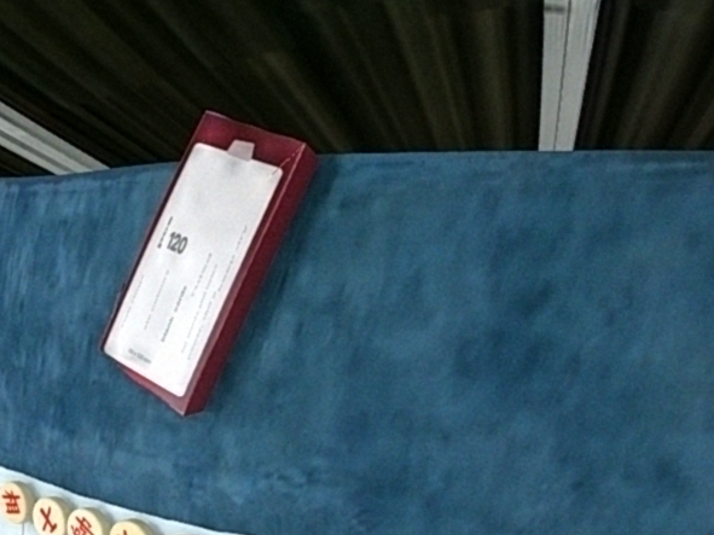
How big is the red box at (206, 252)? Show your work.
True size ≈ 13.2 cm
Opposite edges: (145, 386), (263, 130)
Size in the image = √((263 - 145)² + (386 - 130)²) = 282 px
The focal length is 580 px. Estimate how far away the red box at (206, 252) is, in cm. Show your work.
Distance from the camera = focal length × true size / size in the image = 580 × 13.2 / 282 = 27.1 cm
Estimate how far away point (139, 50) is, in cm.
34.5
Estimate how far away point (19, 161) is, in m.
0.518
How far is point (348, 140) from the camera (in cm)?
50.4
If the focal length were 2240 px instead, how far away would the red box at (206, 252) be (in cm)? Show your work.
Distance from the camera = focal length × true size / size in the image = 2240 × 13.2 / 282 = 104.9 cm
